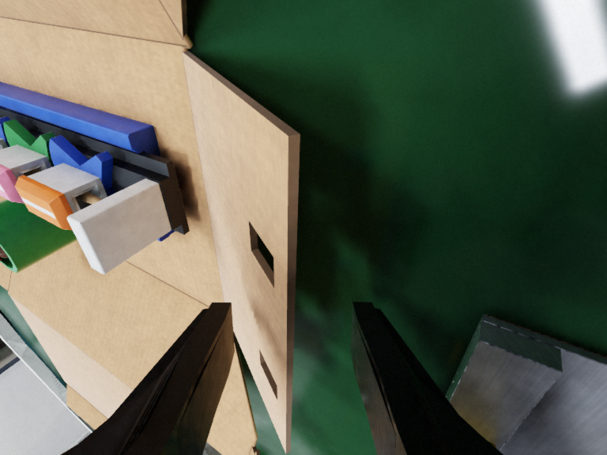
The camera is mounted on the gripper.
My fingers reach the blue slab at [110, 122] once I move 8.8 cm to the left, 7.5 cm up and 4.9 cm forward.
To be level with point [256, 418], the gripper must still advance 13.3 cm.
The horizontal and vertical correction to target point [20, 156] is 14.5 cm to the left and 5.8 cm up.
The left/right displacement of point [314, 359] relative to the tool tip is 1.1 cm to the right.
